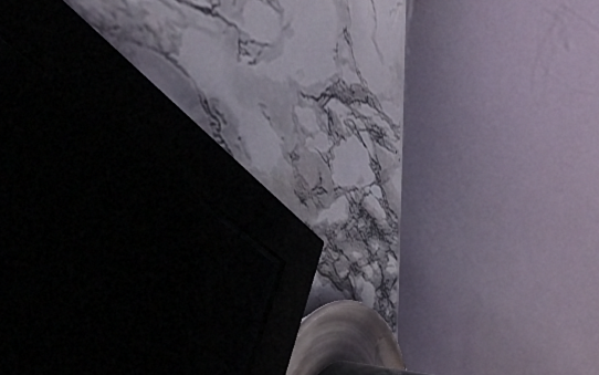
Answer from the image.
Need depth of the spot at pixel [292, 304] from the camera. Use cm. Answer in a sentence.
Seen from the camera, the spot at pixel [292, 304] lies at a depth of 20.4 centimeters.
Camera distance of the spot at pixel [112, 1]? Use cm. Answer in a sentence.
The distance between the lens and the spot at pixel [112, 1] is 27.5 centimeters.
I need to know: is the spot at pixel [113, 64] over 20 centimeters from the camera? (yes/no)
No
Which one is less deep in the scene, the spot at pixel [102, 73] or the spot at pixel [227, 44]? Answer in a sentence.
In the depth comparison of the spot at pixel [102, 73] and the spot at pixel [227, 44], the closer one is the spot at pixel [102, 73].
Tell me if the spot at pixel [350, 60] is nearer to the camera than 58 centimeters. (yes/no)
Yes
